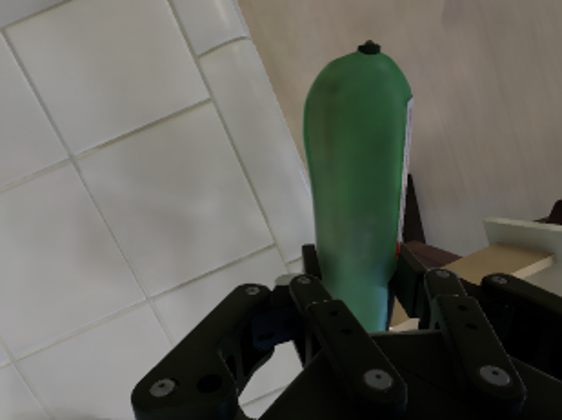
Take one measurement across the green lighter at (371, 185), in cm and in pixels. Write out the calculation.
Real size ≈ 3.8 cm
Edge pixels: (311, 185), (405, 185)
Size in the image = 405 − 311 = 94 px
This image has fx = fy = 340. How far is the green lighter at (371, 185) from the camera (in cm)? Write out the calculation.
Distance from the camera = focal length × real size ÷ size in the image = 340 × 3.8 ÷ 94 = 13.7 cm
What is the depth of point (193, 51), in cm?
23.2
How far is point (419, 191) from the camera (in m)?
1.22
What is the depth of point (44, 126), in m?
0.23
